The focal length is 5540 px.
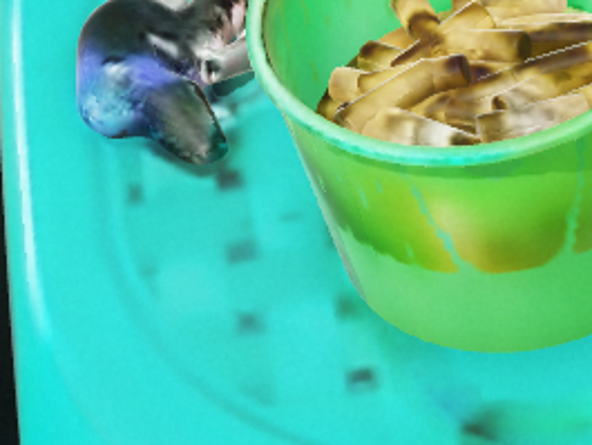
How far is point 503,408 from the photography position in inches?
46.89

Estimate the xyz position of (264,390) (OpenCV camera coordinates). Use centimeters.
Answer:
(-0.7, 3.6, 120.5)

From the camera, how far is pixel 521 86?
3.928ft

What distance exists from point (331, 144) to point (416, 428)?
0.069 m

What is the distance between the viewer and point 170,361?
121.4cm

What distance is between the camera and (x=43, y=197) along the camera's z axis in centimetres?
125.5

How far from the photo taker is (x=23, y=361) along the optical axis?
1.227m

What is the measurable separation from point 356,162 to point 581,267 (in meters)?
0.057

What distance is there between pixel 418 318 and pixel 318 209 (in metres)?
0.052

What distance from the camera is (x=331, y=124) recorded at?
1.164 meters

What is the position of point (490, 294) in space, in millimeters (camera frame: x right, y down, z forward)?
(42, 15, 1188)

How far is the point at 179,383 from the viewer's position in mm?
1209

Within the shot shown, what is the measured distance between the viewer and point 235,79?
4.196 ft

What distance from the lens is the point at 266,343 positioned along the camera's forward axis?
47.84 inches

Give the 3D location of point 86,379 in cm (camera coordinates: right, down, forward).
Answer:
(-4.6, 3.4, 121.2)
